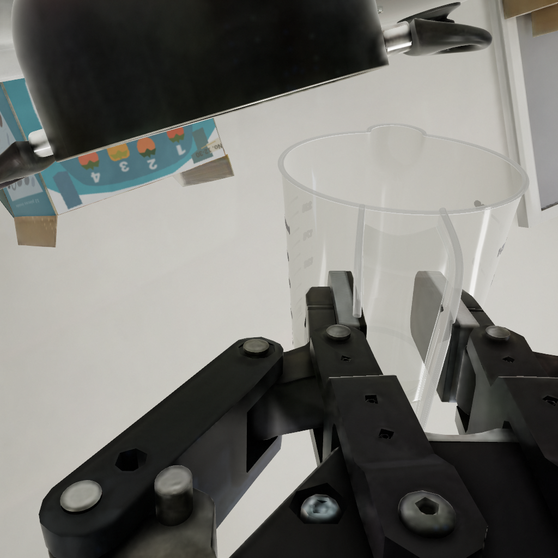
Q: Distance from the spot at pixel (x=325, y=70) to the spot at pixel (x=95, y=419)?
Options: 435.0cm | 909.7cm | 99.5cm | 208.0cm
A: 99.5cm
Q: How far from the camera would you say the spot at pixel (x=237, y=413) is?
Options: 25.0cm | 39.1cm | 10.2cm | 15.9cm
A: 10.2cm
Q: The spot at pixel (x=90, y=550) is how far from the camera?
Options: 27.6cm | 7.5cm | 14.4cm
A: 7.5cm
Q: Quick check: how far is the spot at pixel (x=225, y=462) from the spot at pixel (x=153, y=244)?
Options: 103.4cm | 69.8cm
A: 103.4cm
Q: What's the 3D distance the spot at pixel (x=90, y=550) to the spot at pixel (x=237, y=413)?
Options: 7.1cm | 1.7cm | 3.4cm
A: 3.4cm
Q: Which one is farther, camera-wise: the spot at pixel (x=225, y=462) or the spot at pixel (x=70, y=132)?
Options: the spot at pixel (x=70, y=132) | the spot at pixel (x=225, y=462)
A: the spot at pixel (x=70, y=132)
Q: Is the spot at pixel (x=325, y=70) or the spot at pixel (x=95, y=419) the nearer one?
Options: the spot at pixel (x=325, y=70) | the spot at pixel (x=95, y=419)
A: the spot at pixel (x=325, y=70)
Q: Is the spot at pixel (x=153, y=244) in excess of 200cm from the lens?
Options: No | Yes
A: No
